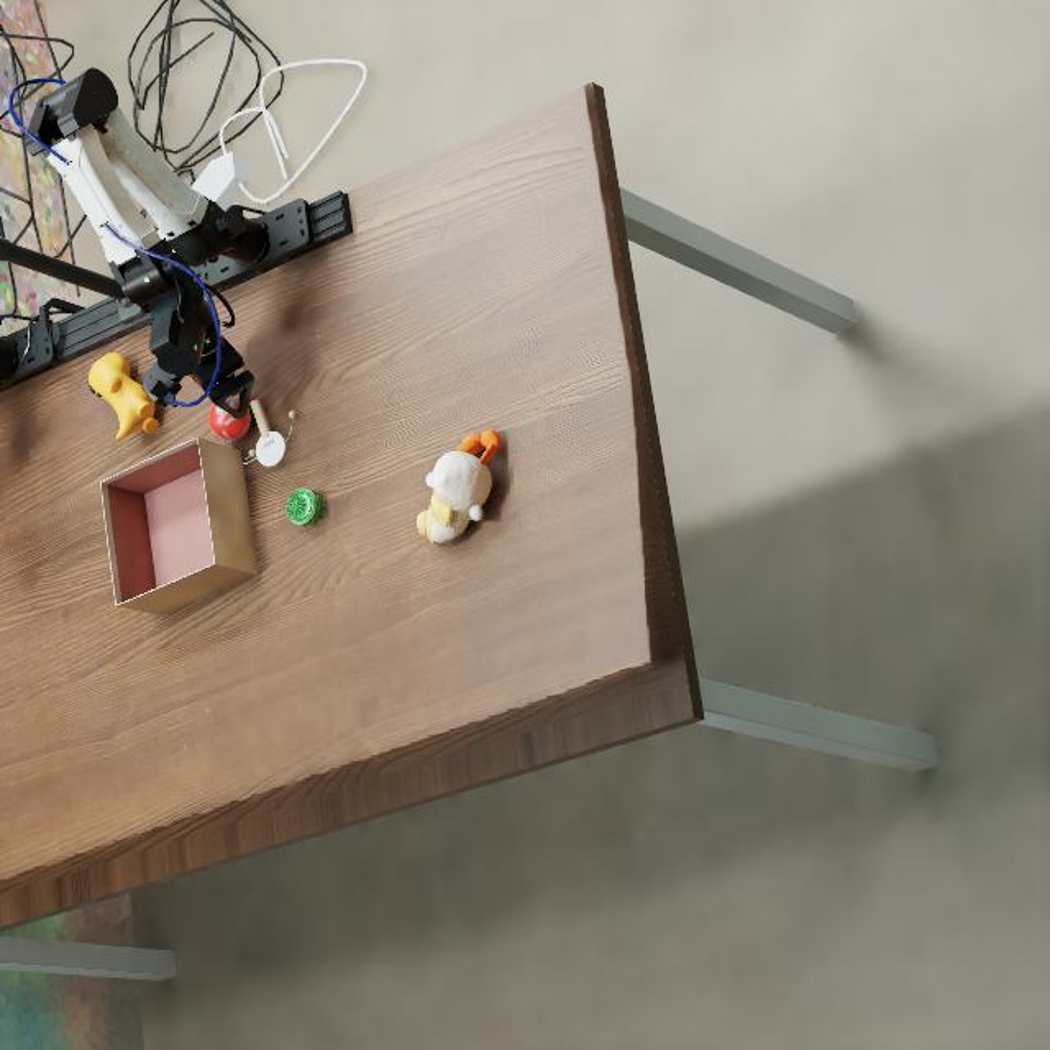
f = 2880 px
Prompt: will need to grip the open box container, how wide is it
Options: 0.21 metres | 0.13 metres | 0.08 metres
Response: 0.21 metres

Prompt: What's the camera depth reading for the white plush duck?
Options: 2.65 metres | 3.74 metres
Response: 3.74 metres

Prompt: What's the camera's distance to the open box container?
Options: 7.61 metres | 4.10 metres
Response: 4.10 metres

